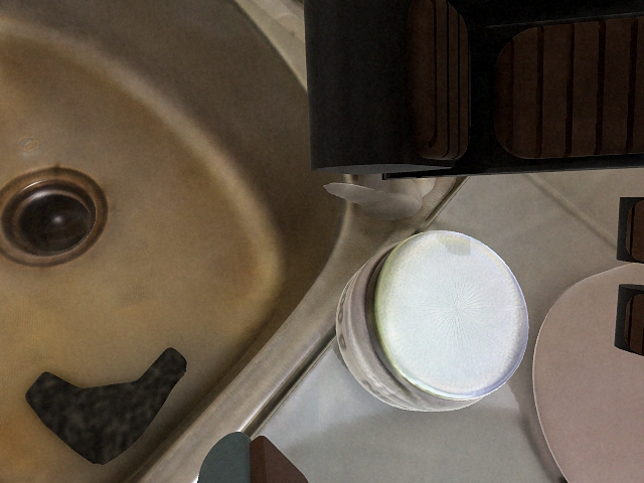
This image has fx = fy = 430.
The spot at (23, 230) is it farther from camera than the tap lever at (380, 194)? Yes.
how far away is the spot at (255, 255) from the camera in this shot
Report lengths in inches. Round it. Reply in plain English. In camera coordinates, the spot at (255, 255) has a depth of 18 in.
Looking at this photo, what's the depth of the spot at (230, 390) (inches)? Round it. Reply in plain English. The spot at (230, 390) is at a depth of 9 in.
How far is the spot at (357, 352) from me, looking through this camera (inches)? Round it. Reply in plain English. From the lens, the spot at (357, 352) is about 8 in away.
How much distance separates the camera from the spot at (163, 135) (inches)? Round it. Reply in plain English. In this image, the depth of the spot at (163, 135) is roughly 19 in.
If I'm looking through this camera, how far away is the spot at (359, 193) (inches)? Round it. Reply in plain English. The camera depth at the spot at (359, 193) is 8 in.
How far back from the lens is the spot at (295, 355) (inches)? Round it. Reply in plain English. Along the camera's viewing axis, the spot at (295, 355) is 9 in out.
how far away is the tap lever at (380, 194) from the spot at (295, 355)
Report lengths in inches. Round it. Reply in plain English. The real-world distance between the spot at (295, 355) and the tap lever at (380, 194) is approximately 4 in.
